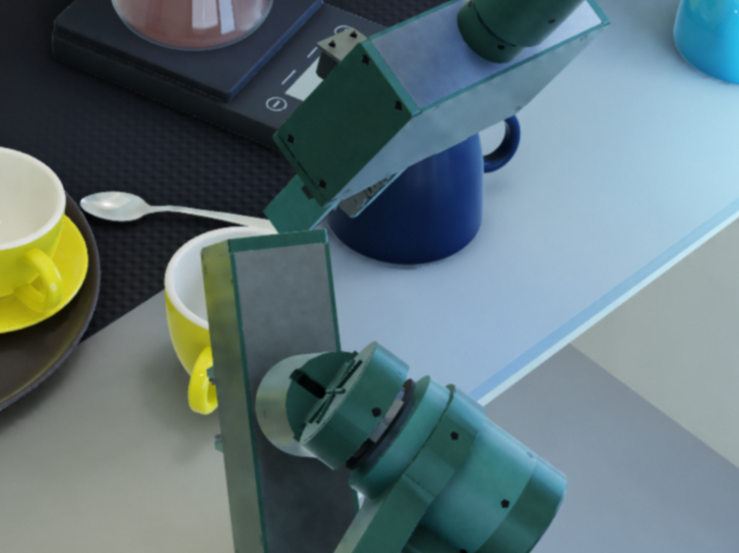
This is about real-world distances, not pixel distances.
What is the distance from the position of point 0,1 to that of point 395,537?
0.993 meters

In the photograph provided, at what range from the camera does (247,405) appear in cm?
146.5

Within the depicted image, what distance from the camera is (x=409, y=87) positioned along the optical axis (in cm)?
157.2

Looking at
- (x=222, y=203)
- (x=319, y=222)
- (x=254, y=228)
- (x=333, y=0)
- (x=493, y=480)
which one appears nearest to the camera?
(x=493, y=480)

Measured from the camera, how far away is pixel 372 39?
5.168ft

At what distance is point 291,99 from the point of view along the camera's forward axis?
2.140 metres

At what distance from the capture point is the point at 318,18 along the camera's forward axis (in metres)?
2.202

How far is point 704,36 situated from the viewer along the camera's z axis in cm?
219.9

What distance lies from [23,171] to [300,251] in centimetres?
57.1

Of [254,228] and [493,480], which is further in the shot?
[254,228]

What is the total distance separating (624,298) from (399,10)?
259 mm

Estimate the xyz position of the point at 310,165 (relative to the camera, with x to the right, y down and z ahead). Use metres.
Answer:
(-0.028, -0.053, 1.622)

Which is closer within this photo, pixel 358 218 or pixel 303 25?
pixel 358 218

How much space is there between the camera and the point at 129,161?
2117 millimetres

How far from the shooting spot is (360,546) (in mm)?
1302

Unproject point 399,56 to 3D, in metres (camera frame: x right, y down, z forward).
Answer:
(0.014, -0.102, 1.579)

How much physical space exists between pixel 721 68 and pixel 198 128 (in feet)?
1.126
